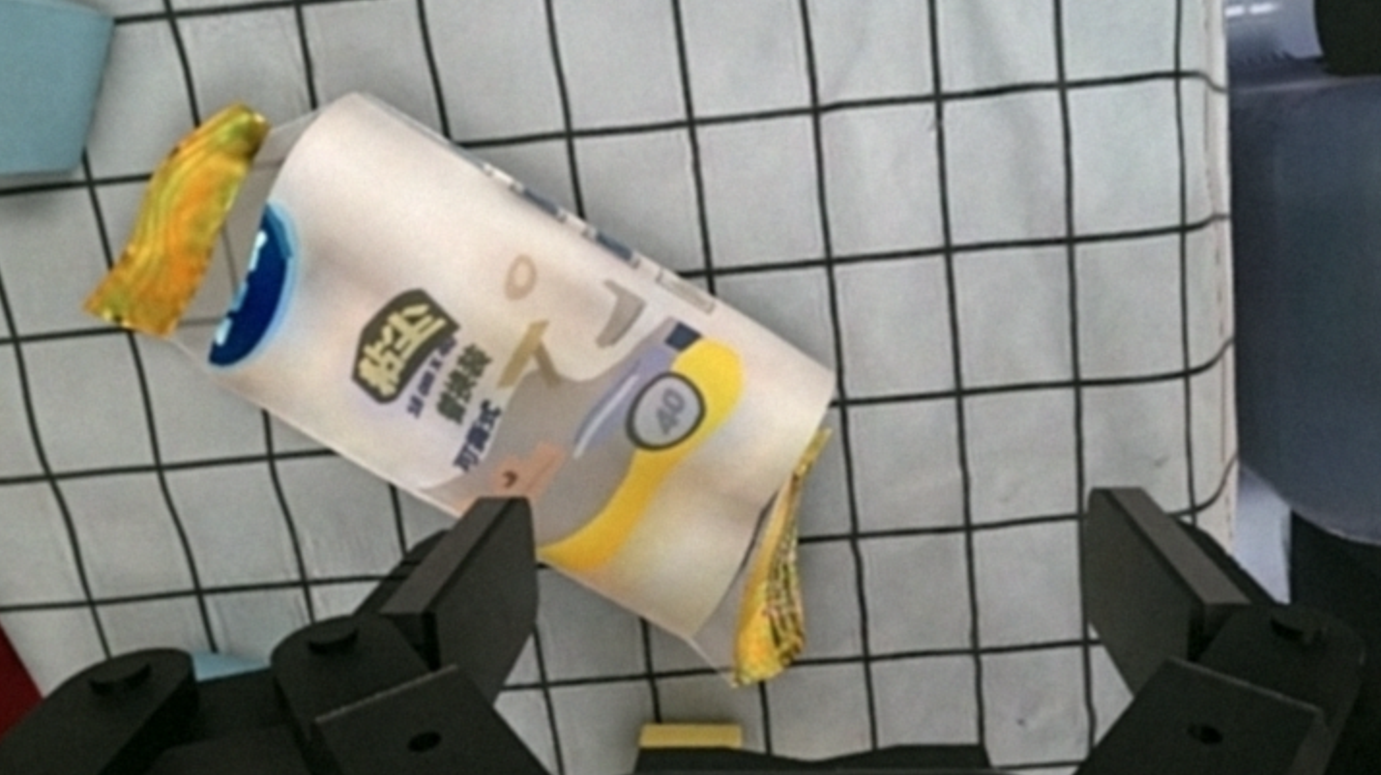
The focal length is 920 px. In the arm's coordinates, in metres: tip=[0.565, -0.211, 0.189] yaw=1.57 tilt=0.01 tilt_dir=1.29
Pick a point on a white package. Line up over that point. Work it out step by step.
White package: pixel (648, 424)
Spot straight below the gripper: (799, 326)
Offset right in the image ≈ -0.043 m
Offset up in the image ≈ -0.016 m
Image right, in the arm's axes = (cos(yaw), sin(yaw)) = (cos(1.57), sin(1.57)) = (0.001, 1.000)
Image up, in the arm's axes = (-sin(yaw), cos(yaw)) = (-1.000, 0.001)
Move = offset right · image right + offset up · image up = -0.043 · (0.001, 1.000) + (-0.016) · (-1.000, 0.001) = (0.016, -0.043) m
Goal = tip + move = (0.565, -0.211) + (0.016, -0.043) = (0.581, -0.254) m
Length of the move = √(0.016² + (-0.043)²) = 0.046 m
Lined up before moving (within 0.02 m)? 0.046 ≥ 0.02, so no
